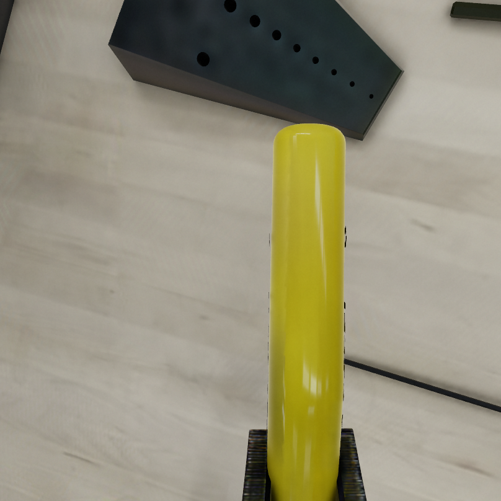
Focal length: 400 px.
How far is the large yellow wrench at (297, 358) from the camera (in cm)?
9.5
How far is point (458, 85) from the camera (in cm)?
28.9
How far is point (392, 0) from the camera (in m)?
0.286
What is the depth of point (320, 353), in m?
0.089
